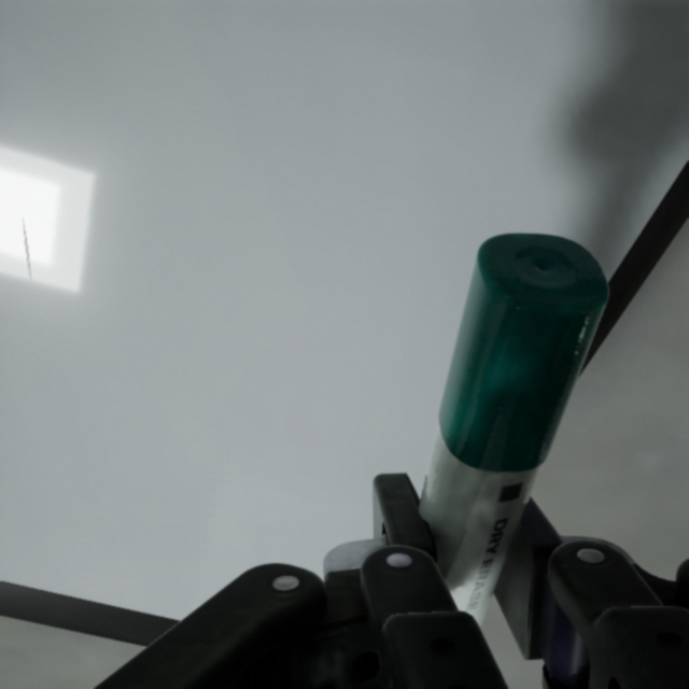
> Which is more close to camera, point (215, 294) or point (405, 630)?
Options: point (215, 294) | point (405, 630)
point (405, 630)
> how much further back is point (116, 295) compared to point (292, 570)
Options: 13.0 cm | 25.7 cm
13.0 cm
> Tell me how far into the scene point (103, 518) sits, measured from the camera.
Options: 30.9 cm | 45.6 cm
30.9 cm
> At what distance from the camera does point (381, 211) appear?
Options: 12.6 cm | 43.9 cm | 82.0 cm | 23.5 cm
23.5 cm
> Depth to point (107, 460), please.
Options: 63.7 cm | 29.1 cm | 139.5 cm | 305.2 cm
29.1 cm
